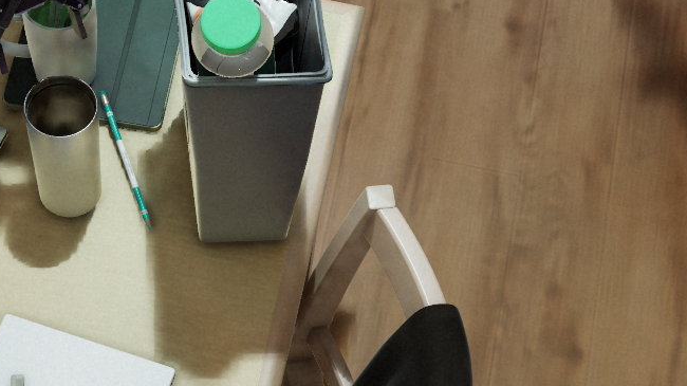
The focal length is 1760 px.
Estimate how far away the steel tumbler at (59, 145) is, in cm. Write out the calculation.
Actual size ≈ 7.5 cm
Endpoints: (30, 147), (99, 144)
Apparent size = √((99 - 30)² + (147 - 144)²) = 69 px
Distance = focal length × actual size / apparent size = 1760 × 7.5 / 69 = 191.3 cm
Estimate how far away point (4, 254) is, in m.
2.019
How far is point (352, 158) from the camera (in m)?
2.984
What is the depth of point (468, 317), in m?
2.850
